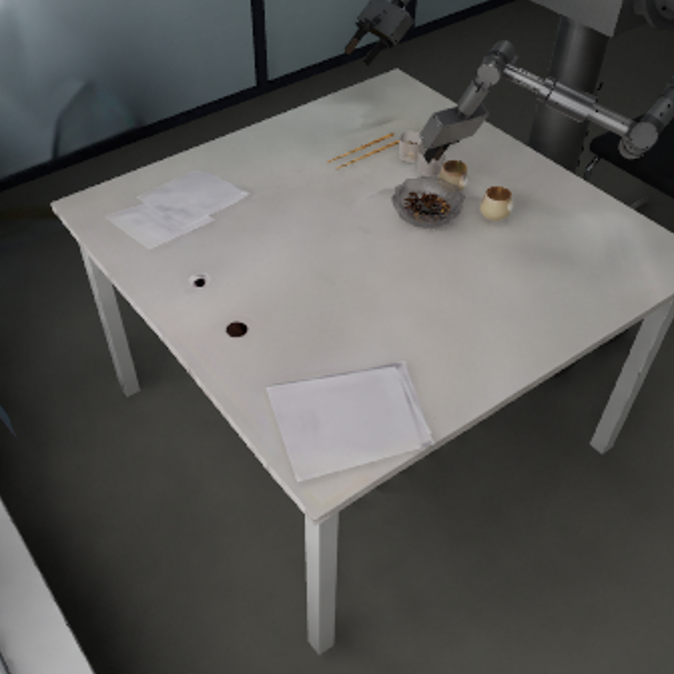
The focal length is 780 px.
Relative to the white sheets at pixel (x=360, y=406), how far back does the translucent bowl at pixel (x=436, y=187) sit? Measure in m. Just the number.
=> 0.49
Relative to the spot at (x=221, y=372), how far back does the spot at (x=578, y=207) sit? Measure in m. Just the number.
=> 0.42
Can you tell me whether the white sheet at pixel (x=137, y=223) or the spot at (x=289, y=488) is closer to the camera?
=> spot at (x=289, y=488)
